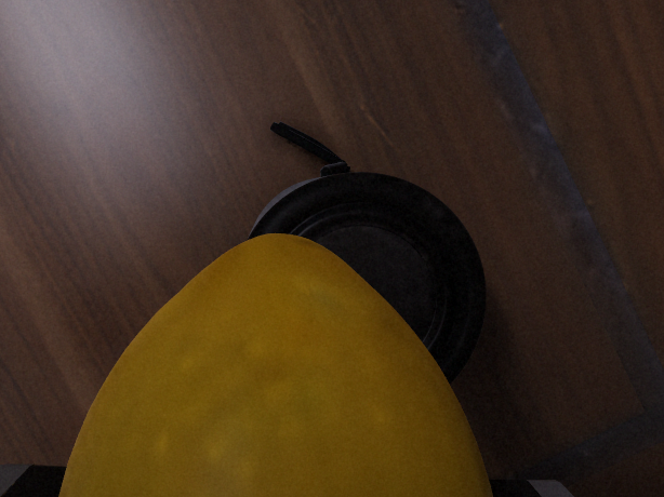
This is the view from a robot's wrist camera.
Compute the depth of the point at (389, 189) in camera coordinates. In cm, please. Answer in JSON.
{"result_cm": 16.2}
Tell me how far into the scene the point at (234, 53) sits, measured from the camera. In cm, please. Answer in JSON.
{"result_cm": 24.6}
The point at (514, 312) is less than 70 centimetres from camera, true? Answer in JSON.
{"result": true}
